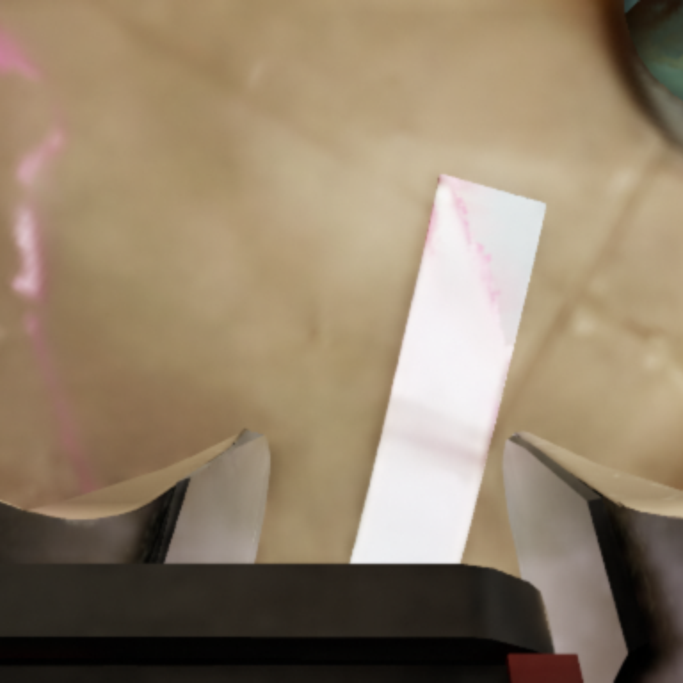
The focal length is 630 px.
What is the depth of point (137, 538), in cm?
8.0
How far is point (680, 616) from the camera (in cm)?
6.6
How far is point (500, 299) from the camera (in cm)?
18.6
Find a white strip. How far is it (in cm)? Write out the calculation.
Pixel: (409, 466)
Edges: (397, 368), (502, 393)
Apparent span = √((502 - 397)² + (393 - 368)²) = 108 px
True span ≈ 3.2 cm
Distance from the camera = focal length × true span / apparent span = 630 × 3.2 / 108 = 18.7 cm
